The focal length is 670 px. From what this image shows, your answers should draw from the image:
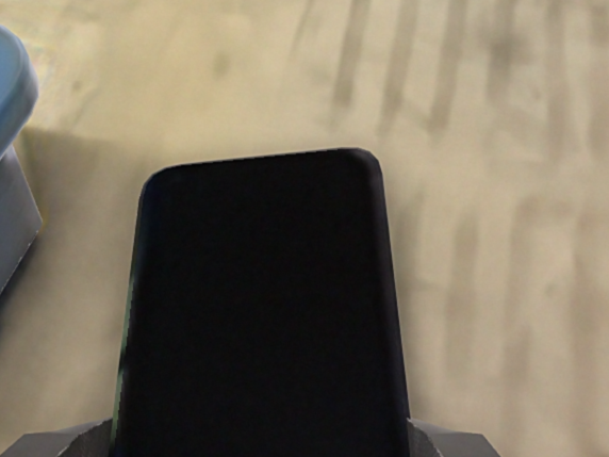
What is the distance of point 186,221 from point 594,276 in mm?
132

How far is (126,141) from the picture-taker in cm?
24.8

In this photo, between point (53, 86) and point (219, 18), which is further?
point (219, 18)

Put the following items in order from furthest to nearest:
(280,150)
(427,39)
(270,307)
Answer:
(427,39), (280,150), (270,307)

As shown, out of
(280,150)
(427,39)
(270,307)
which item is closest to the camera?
(270,307)

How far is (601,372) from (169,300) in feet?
0.424

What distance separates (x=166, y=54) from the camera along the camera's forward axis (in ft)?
0.891

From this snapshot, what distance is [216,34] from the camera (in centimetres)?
27.8

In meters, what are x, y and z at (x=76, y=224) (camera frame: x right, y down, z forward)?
(-0.078, -0.002, 0.229)

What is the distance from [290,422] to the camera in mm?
173

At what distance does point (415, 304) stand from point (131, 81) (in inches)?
5.56

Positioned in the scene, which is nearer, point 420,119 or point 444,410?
point 444,410

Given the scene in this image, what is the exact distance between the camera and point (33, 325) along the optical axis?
209 mm

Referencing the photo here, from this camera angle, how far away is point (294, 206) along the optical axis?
0.209 m

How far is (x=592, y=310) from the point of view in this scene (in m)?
0.214

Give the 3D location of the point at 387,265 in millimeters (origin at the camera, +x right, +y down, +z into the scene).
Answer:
(24, 11, 198)

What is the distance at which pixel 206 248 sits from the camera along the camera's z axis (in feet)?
0.659

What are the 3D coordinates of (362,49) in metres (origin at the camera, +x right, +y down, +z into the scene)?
(0.024, -0.073, 0.274)

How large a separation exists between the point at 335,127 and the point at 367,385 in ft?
0.359

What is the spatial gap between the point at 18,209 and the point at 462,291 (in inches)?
5.56

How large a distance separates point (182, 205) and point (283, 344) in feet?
0.186

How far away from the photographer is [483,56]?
27.2 cm

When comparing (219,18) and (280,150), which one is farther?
(219,18)
